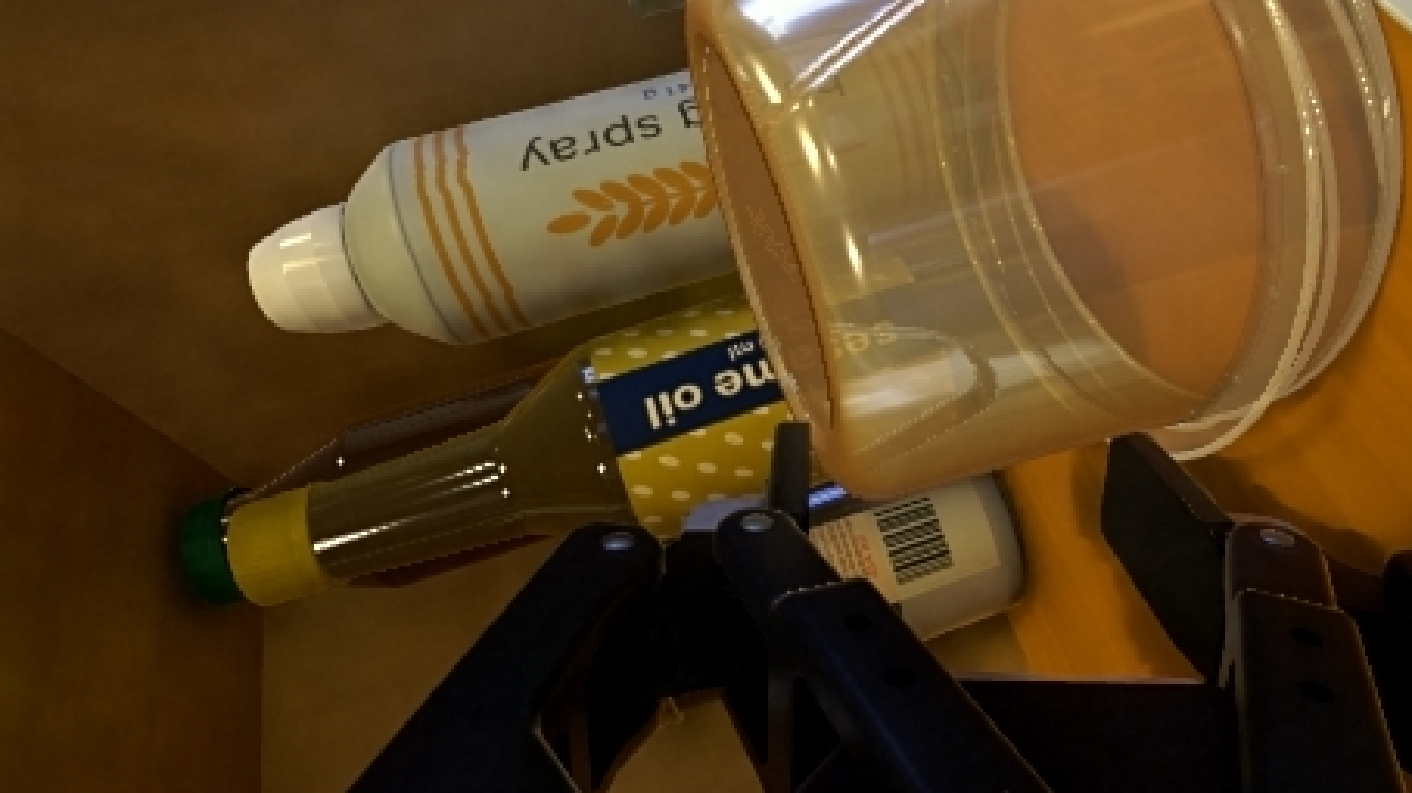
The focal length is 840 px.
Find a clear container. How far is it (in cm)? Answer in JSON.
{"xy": [1037, 222], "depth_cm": 10.4}
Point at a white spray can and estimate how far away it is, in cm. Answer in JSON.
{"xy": [471, 197], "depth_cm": 19.9}
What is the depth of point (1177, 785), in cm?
7.7
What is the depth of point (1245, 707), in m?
0.081
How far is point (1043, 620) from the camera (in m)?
0.295
